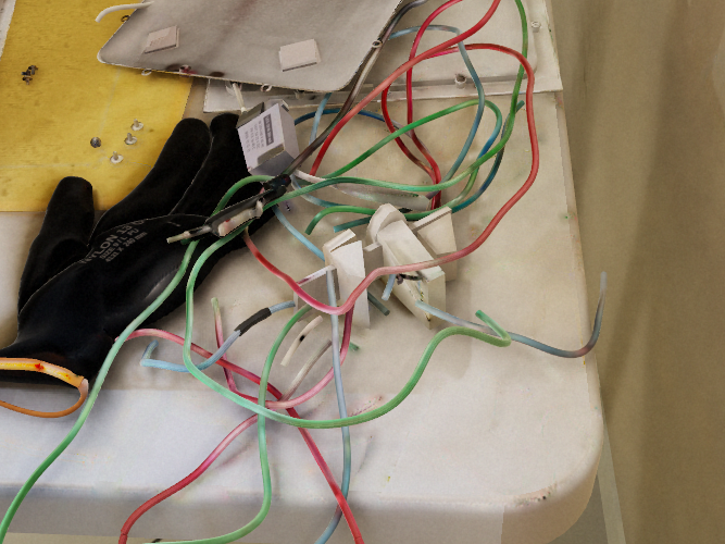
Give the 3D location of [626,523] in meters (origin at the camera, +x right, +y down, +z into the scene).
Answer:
(0.286, 0.273, 1.099)

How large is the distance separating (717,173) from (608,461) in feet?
1.734

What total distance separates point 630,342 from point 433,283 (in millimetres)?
639

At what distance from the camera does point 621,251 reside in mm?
1094

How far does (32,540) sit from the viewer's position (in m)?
1.214

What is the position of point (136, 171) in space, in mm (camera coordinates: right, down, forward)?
(-135, -60, 578)

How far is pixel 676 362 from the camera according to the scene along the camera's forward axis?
868 millimetres

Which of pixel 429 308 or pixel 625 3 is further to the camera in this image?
pixel 625 3

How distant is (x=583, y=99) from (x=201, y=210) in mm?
896

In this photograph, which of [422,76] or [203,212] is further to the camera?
[422,76]

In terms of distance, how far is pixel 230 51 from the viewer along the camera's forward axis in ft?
2.070

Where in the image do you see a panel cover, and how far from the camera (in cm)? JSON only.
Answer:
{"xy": [246, 5], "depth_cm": 66.5}

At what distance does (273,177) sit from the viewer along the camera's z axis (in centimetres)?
53.8

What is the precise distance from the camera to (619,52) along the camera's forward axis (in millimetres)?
1081

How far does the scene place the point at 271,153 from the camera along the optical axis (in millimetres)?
541

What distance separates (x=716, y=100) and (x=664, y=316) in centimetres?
24.0

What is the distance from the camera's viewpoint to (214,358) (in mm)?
464

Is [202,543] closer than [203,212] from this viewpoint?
Yes

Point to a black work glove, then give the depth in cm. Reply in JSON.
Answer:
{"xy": [83, 295], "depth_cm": 49.2}
